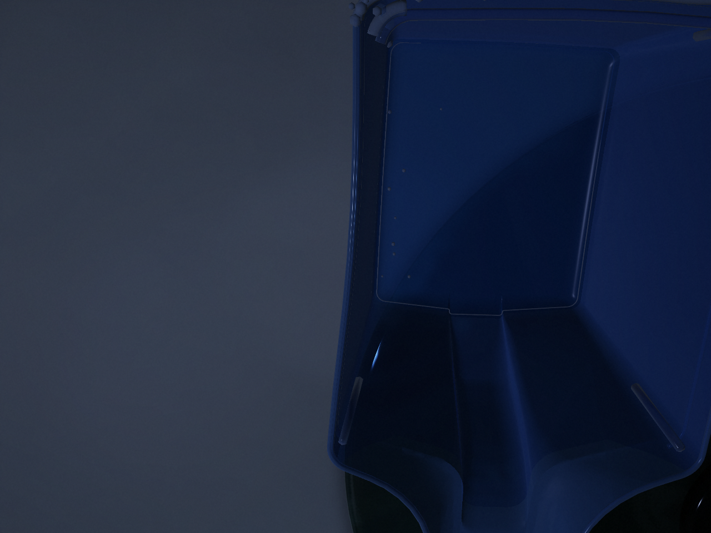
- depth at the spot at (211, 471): 10.5 inches
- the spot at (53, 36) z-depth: 8.7 inches
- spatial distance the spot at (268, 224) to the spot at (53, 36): 3.0 inches
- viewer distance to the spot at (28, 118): 9.0 inches
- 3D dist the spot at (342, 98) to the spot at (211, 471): 5.0 inches
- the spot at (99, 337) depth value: 9.8 inches
